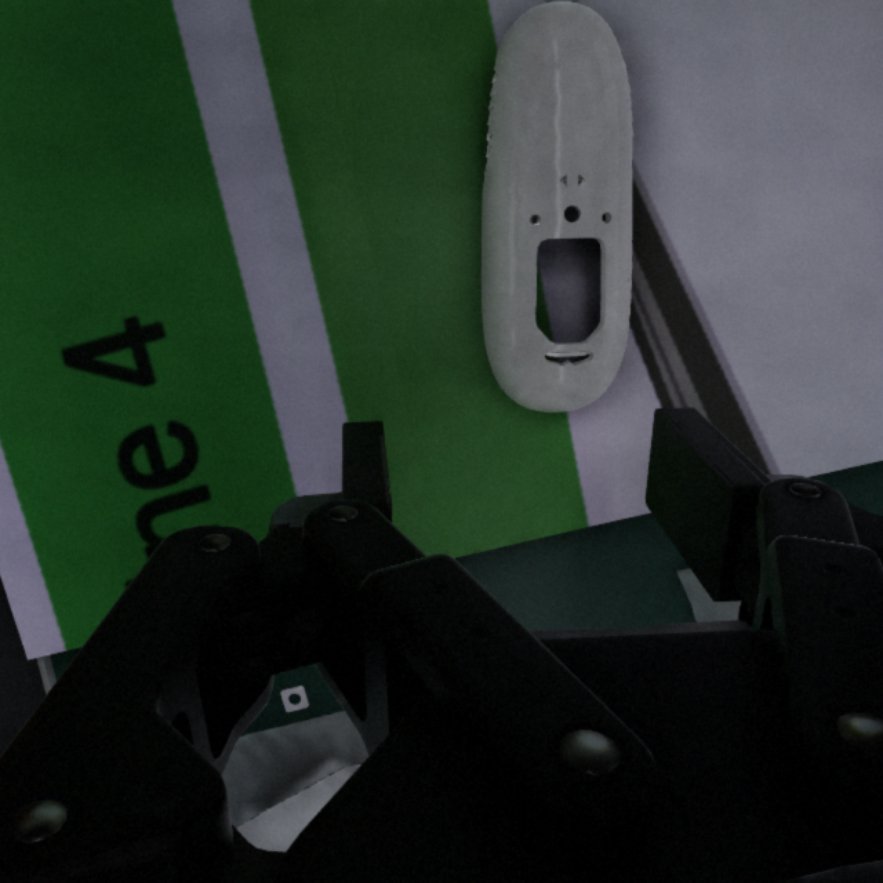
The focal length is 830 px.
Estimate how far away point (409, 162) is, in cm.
20.7
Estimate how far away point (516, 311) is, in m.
0.200
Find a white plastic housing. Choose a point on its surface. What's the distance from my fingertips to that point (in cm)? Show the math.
Where the fingertips would meet: pixel (513, 449), depth ≈ 17.4 cm
White plastic housing: pixel (581, 113), depth ≈ 19.0 cm
Ahead = object depth - fingertip depth = 19.0 - 17.4 = 1.6 cm
Right of the fingertips ≈ 1.8 cm
Down from the fingertips ≈ -7.7 cm
Total distance = sqrt(ahead^2 + right^2 + down^2) = sqrt(1.6^2 + 1.8^2 + (-7.7)^2) = 8.1 cm
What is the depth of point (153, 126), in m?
0.202
